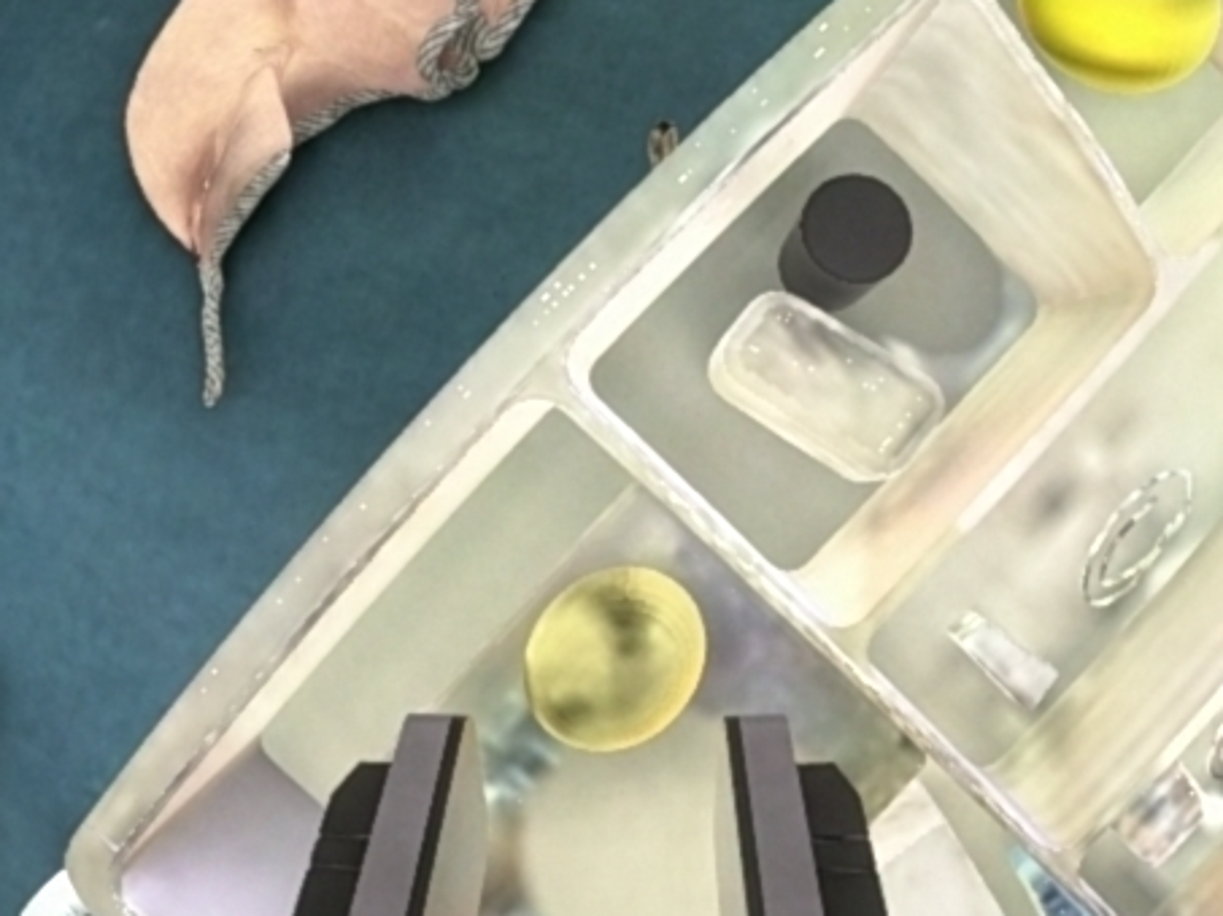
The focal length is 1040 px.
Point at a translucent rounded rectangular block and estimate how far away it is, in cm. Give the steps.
Position in the image: (889, 425)
Endpoints: (731, 325), (920, 449)
Apparent span = √((920 − 731)² + (449 − 325)²) = 226 px
Physical span ≈ 3.1 cm
Depth = focal length × physical span / apparent span = 1040 × 3.1 / 226 = 14.3 cm
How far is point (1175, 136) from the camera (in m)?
0.149
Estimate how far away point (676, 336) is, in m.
0.156
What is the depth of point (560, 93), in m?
0.321
